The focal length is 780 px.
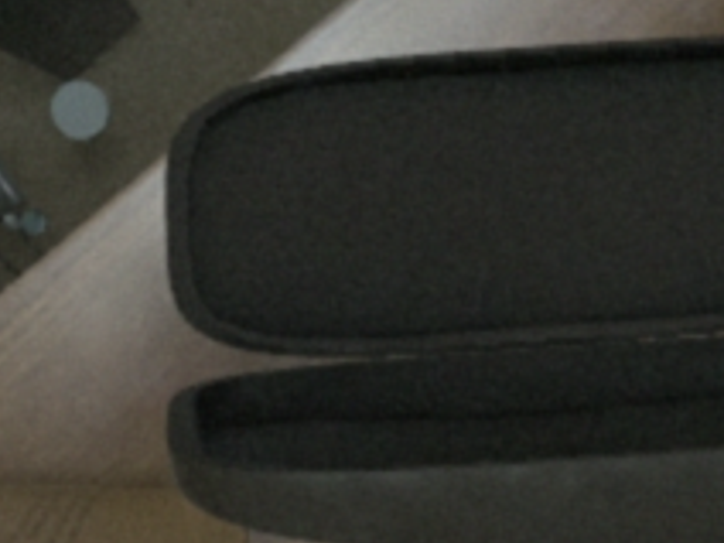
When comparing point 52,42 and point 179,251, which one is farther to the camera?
point 52,42

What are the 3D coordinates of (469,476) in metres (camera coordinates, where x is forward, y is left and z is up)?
(0.111, -0.015, -0.029)

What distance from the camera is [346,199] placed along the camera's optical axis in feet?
0.589

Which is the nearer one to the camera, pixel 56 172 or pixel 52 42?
pixel 52 42

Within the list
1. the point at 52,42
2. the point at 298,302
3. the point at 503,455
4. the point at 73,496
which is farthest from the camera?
the point at 52,42

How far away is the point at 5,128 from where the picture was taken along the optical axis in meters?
1.110

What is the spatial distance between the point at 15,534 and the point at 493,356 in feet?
0.662

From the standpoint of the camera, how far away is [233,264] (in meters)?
0.174

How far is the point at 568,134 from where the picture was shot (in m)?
0.188

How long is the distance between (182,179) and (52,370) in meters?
0.194

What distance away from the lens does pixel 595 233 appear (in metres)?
0.192

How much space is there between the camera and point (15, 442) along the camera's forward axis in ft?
1.047

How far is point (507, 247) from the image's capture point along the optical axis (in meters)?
0.189

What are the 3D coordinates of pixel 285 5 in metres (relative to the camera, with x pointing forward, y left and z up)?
(1.150, 0.117, 0.378)

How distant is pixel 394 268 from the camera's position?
0.603ft

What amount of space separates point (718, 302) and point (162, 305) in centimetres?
20.9

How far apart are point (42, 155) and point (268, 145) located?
1.062 meters
